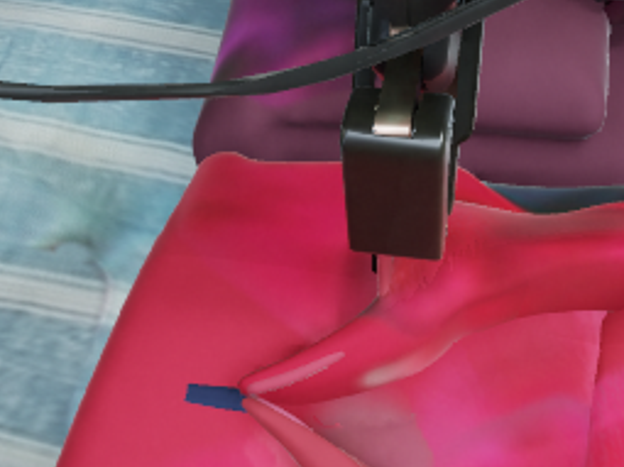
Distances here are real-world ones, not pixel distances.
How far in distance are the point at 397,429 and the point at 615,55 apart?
236 mm

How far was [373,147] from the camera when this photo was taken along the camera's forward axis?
1.167ft

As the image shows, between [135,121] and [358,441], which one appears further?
[135,121]

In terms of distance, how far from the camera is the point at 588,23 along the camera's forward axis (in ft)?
1.856

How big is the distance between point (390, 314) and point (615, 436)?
0.078m

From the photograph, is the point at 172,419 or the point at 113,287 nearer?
the point at 172,419

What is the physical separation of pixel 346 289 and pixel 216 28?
0.266m

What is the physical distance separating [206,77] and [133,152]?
5.6 centimetres

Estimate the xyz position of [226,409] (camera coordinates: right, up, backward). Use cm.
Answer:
(-2.6, -5.3, -42.6)

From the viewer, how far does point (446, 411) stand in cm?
43.9

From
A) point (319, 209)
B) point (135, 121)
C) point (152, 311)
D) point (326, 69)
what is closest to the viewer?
point (326, 69)

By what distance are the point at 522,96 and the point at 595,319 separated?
12.2 cm

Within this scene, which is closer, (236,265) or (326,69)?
(326,69)

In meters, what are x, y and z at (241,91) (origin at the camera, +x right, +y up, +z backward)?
(-0.019, 0.038, -0.374)

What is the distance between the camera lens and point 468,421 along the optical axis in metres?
0.437

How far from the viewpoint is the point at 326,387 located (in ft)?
1.409

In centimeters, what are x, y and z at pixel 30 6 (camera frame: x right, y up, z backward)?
(-14.3, 11.5, -70.5)

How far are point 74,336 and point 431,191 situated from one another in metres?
0.254

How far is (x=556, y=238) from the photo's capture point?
445mm

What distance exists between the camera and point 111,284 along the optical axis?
595mm

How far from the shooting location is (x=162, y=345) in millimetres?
444

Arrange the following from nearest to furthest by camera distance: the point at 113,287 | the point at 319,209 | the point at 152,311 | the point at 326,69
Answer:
1. the point at 326,69
2. the point at 152,311
3. the point at 319,209
4. the point at 113,287

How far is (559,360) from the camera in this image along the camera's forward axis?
44.9 centimetres
